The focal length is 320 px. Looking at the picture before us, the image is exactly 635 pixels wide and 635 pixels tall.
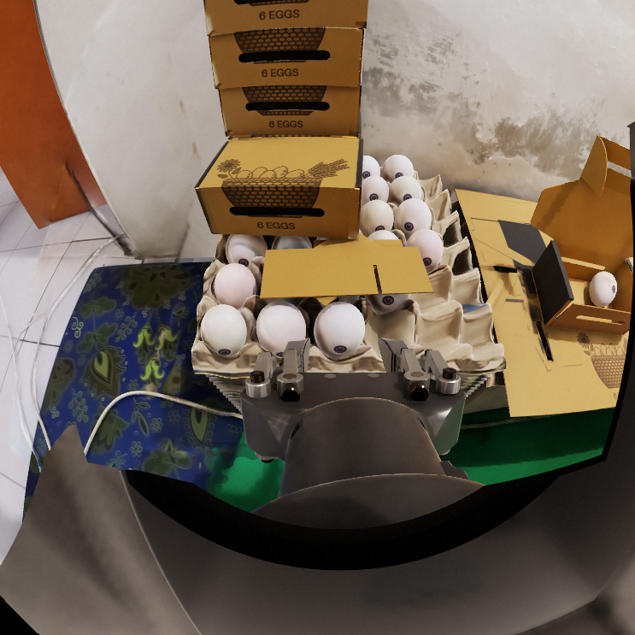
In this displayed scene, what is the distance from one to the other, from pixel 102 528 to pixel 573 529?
2.7 centimetres

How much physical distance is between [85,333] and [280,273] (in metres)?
0.510

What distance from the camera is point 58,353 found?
50.0 cm

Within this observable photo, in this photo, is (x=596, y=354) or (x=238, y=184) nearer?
(x=238, y=184)

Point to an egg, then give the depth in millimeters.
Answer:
[338,328], 251 millimeters

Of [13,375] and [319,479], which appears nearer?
[319,479]

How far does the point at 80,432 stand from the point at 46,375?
17.6 cm

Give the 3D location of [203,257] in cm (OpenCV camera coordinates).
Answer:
(-23.7, -12.0, 62.3)

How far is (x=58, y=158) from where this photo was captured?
589 mm

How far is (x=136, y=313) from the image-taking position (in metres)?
0.546

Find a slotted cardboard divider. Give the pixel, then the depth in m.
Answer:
[358,266], 0.272 m

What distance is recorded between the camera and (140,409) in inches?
17.61

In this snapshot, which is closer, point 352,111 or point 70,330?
point 352,111

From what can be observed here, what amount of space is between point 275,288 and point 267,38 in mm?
235

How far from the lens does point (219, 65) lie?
0.768 feet

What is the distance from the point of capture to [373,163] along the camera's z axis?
38.0 cm

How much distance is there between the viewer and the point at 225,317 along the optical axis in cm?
25.5

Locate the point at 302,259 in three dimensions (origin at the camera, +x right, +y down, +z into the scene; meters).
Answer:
(-0.013, -0.051, 0.278)

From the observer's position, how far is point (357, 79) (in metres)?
0.237
